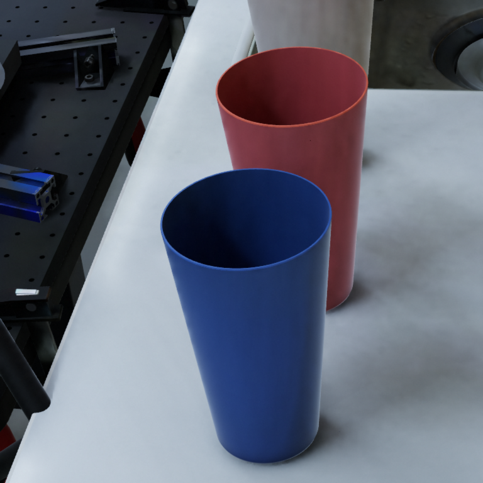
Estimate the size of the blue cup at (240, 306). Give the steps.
Physical size ≈ 16.5 cm
Opposite edges: (231, 454), (249, 168)
Size in the image = √((249 − 231)² + (454 − 168)²) = 287 px
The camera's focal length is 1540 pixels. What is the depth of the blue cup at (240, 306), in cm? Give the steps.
Distance = focal length × physical size / size in the image = 1540 × 16.5 / 287 = 88.5 cm
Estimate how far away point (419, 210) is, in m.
1.07
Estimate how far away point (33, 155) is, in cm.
137.8
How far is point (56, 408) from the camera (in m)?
0.94
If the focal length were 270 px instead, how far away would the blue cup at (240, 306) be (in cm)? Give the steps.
Distance = focal length × physical size / size in the image = 270 × 16.5 / 287 = 15.5 cm
